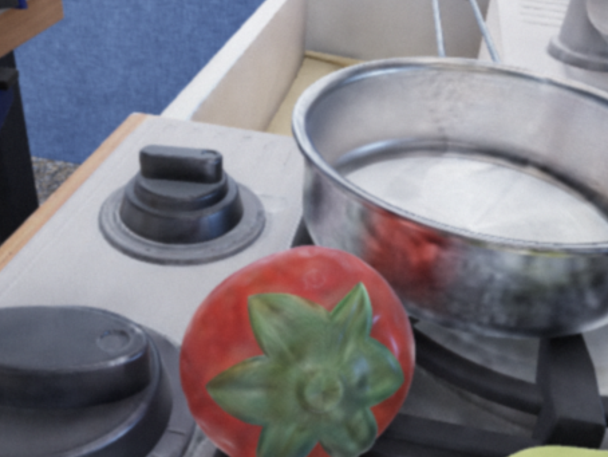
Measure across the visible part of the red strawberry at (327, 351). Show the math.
Real size ≈ 4.0 cm
Opposite edges: (186, 399), (410, 324)
Size in pixels = √((410 − 186)² + (399 − 324)²) = 236 px
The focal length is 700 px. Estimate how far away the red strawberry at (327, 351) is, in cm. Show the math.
Distance = focal length × real size ÷ size in pixels = 700 × 4.0 ÷ 236 = 11.9 cm
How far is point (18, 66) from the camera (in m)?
1.15
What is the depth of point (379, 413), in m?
0.12
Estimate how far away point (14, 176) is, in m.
0.49
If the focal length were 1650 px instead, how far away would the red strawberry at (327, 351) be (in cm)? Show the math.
Distance = focal length × real size ÷ size in pixels = 1650 × 4.0 ÷ 236 = 28.0 cm
